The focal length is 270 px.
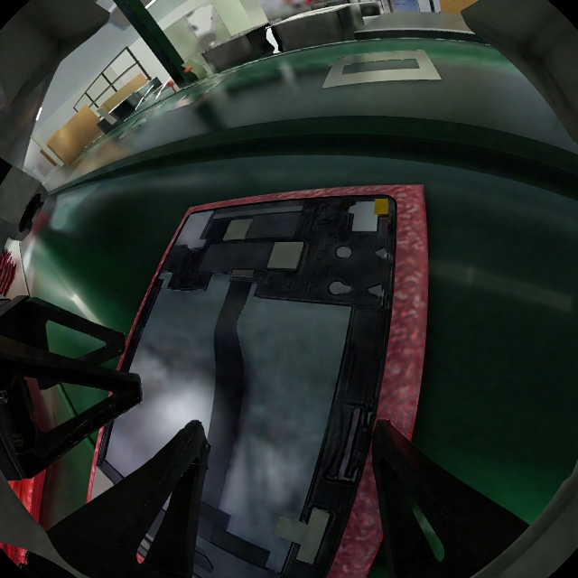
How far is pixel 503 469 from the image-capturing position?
0.230 feet

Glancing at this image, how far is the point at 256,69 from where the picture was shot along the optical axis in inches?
15.86

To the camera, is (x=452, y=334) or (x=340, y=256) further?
(x=340, y=256)

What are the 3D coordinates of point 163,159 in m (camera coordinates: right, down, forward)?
(-0.164, -0.170, 0.296)

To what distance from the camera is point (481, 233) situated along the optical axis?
0.402 ft

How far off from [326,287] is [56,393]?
293mm

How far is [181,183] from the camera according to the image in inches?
10.51

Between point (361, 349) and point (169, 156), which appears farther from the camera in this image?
point (169, 156)

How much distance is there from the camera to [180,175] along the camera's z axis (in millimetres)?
280

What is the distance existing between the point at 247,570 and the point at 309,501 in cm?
5.1

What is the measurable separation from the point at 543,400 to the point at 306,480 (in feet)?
0.373

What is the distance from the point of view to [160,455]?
6.3cm

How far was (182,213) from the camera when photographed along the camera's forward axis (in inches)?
9.21

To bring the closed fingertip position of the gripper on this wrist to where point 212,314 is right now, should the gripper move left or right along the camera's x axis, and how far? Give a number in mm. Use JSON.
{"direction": "left", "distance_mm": 44}

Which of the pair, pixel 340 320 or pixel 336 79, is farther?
pixel 336 79

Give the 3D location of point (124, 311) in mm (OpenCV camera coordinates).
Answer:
(-144, 19, 203)

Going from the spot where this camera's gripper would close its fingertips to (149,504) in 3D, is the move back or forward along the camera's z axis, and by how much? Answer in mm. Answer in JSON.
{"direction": "back", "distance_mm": 47}

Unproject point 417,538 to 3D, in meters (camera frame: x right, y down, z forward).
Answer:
(0.044, 0.086, 0.055)

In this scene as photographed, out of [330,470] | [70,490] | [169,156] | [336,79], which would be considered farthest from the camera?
[169,156]

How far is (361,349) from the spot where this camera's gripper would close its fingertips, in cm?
4.7

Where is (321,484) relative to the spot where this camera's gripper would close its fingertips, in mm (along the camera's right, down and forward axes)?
(13, 24, -3)

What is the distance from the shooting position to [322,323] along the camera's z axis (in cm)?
12.3

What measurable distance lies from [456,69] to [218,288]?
0.362 metres

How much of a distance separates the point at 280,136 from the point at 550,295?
0.224m

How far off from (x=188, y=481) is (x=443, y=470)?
83 millimetres

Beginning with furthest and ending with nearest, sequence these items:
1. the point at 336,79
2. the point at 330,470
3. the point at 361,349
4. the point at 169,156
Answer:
the point at 169,156 > the point at 336,79 > the point at 361,349 > the point at 330,470

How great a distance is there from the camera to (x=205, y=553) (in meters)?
0.081
